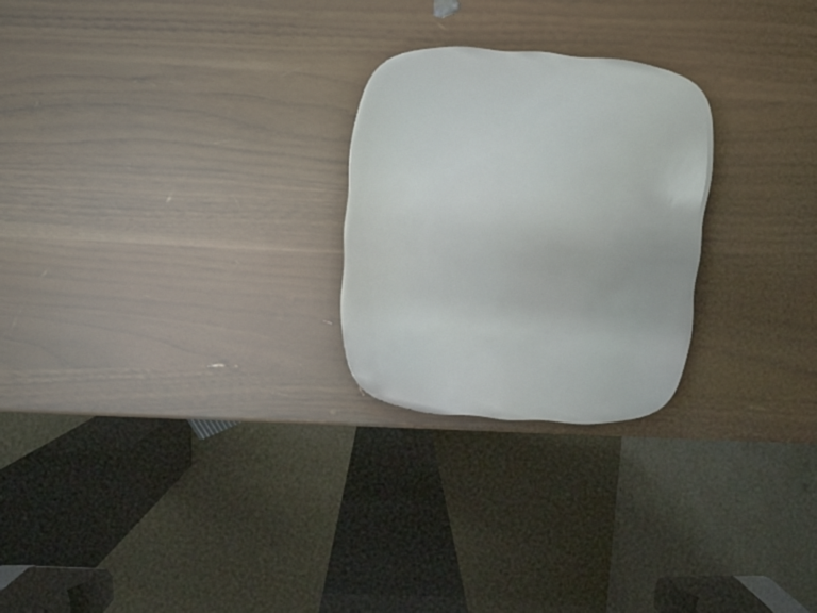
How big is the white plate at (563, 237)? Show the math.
Actual size: about 21.6 cm
Opposite edges: (509, 420), (540, 51)
Apparent size = sqrt((540 - 509)^2 + (420 - 51)^2) = 370 px
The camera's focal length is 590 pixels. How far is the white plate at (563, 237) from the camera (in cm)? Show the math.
Distance = focal length * actual size / apparent size = 590 * 21.6 / 370 = 34.4 cm
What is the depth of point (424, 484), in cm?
84.5
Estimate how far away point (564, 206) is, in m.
0.355
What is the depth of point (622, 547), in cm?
124.6
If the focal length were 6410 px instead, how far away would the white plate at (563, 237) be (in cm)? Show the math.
Distance = focal length * actual size / apparent size = 6410 * 21.6 / 370 = 374.2 cm
